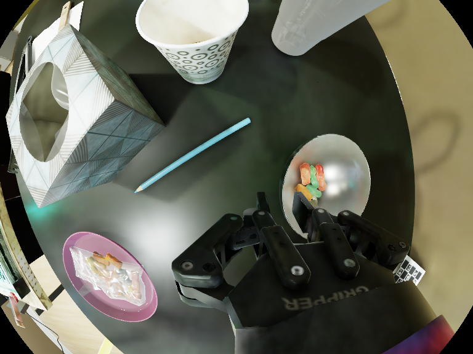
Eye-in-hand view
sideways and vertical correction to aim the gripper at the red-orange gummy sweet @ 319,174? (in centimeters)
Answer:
right 7 cm, up 0 cm
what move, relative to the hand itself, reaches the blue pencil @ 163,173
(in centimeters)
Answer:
left 13 cm, up 1 cm, forward 5 cm
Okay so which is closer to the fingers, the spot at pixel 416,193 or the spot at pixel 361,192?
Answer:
the spot at pixel 361,192
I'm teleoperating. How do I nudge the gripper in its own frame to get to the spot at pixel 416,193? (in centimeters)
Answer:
right 36 cm, down 5 cm, forward 10 cm
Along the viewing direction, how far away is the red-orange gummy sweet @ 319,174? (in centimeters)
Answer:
about 23 cm
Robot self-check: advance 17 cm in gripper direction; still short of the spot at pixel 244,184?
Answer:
no
